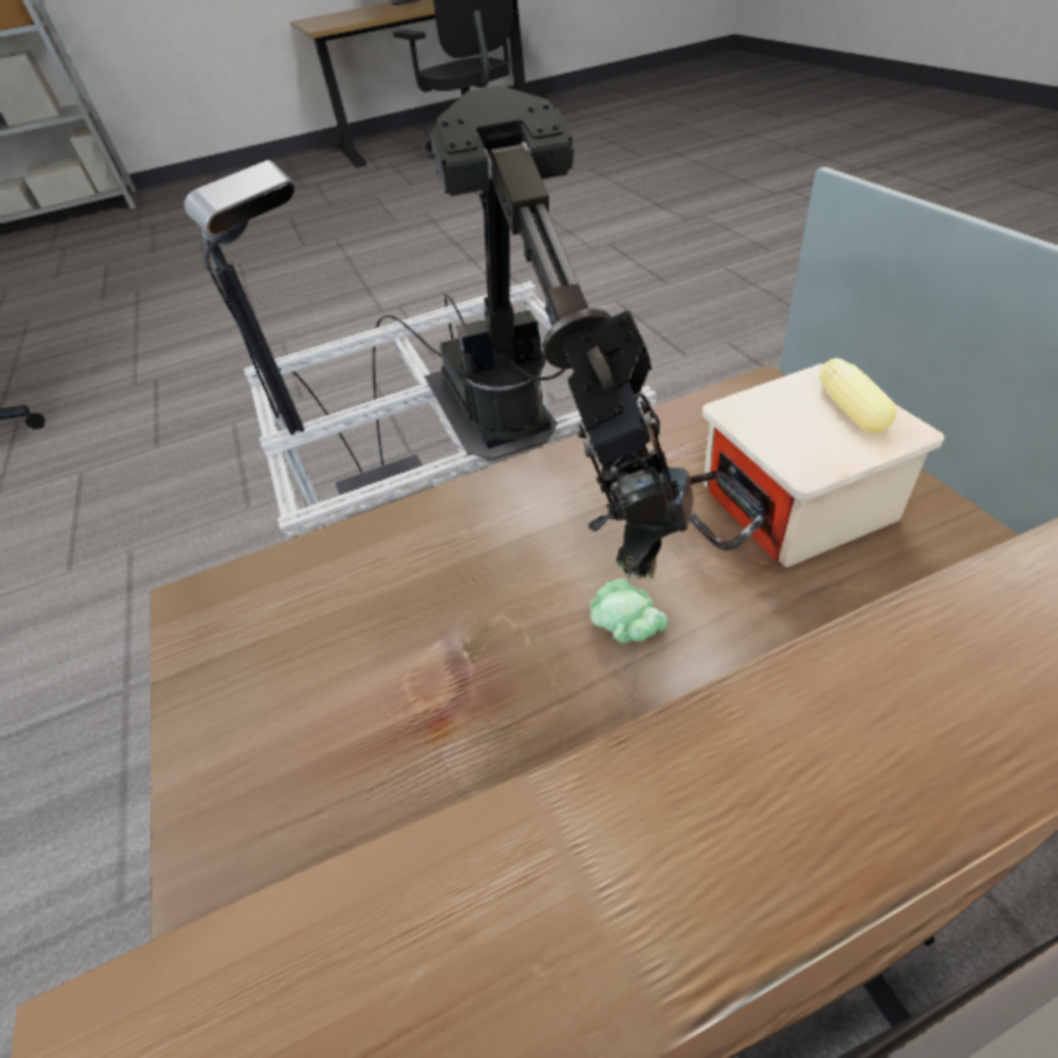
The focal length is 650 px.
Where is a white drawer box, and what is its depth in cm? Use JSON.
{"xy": [764, 470], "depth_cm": 57.6}
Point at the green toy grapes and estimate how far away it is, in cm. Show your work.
Position in the image: (637, 610)
Edge pixels: (601, 588), (648, 636)
Span in pixels = sqrt((648 - 601)**2 + (636 - 588)**2) = 67 px
Real span ~ 6.0 cm
Depth = focal length * real span / span in pixels = 650 * 6.0 / 67 = 58.2 cm
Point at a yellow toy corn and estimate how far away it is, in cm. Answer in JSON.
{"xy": [862, 389], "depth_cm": 57.9}
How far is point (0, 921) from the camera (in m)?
1.164
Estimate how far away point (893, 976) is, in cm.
96.7
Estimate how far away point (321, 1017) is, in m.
0.302
